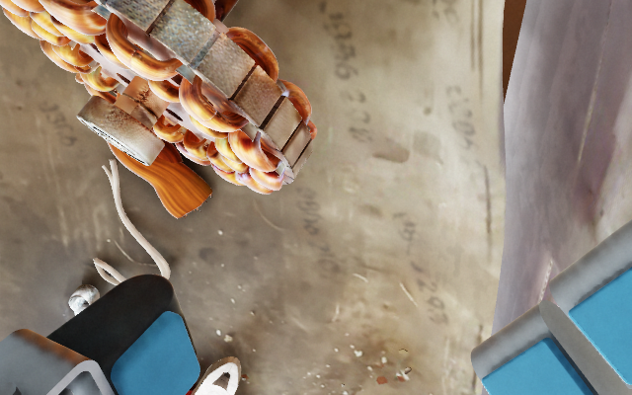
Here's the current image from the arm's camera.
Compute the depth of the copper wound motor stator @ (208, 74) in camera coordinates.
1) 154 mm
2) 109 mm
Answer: 1
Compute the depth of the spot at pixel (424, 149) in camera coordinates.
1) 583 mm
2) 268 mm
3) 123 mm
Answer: 2
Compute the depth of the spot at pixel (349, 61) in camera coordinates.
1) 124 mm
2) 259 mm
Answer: 2
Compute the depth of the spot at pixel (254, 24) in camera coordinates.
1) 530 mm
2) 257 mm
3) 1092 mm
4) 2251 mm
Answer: 2
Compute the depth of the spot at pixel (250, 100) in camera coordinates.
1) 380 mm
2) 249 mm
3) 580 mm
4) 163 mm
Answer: 4
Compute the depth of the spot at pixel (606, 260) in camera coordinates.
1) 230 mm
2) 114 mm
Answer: 2
